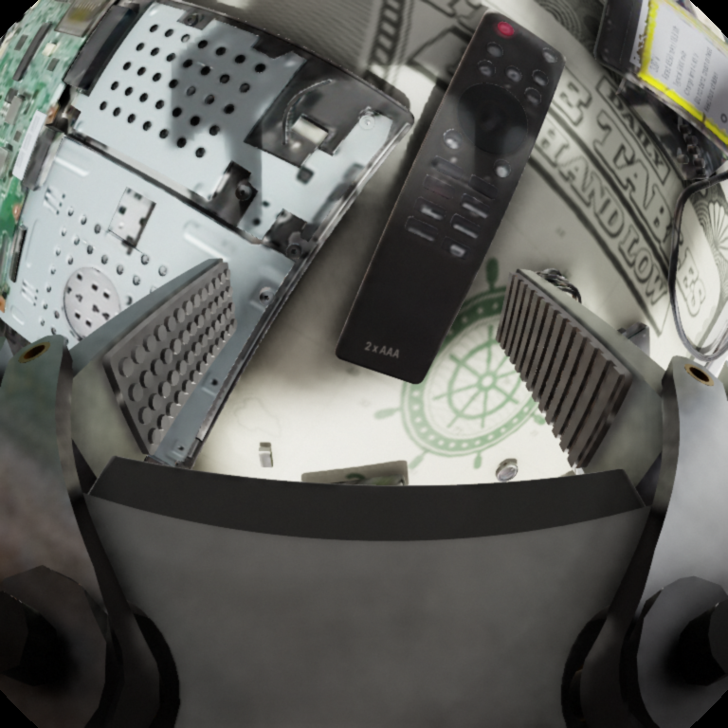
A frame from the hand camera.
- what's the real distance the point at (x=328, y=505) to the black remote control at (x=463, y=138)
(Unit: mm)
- It's about 133 mm.
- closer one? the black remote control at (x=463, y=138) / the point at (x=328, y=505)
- Going with the point at (x=328, y=505).
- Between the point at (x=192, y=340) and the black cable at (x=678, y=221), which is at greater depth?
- The black cable at (x=678, y=221), I'd say.
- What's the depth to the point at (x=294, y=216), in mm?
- 119 mm from the camera.
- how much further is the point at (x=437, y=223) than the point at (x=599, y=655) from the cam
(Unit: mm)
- My estimate is 109 mm.
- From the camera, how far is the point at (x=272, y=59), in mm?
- Roughly 88 mm from the viewpoint.
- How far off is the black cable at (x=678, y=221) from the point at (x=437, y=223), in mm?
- Roughly 171 mm in a straight line.
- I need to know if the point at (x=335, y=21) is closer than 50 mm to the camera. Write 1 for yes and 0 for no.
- 0
